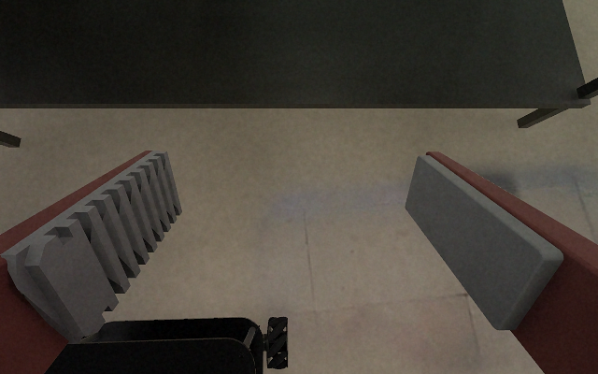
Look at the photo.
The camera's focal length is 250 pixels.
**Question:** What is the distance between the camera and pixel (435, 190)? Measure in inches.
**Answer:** That's 2.4 in.

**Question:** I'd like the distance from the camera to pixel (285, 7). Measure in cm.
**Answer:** Around 92.3 cm.

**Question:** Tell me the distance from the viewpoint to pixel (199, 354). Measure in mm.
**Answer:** Its depth is about 620 mm.

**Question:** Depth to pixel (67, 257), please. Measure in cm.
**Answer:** Roughly 3.8 cm from the viewpoint.

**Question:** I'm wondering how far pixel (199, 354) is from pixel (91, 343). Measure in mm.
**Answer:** It's about 272 mm.

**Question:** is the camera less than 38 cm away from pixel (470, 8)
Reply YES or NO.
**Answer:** NO

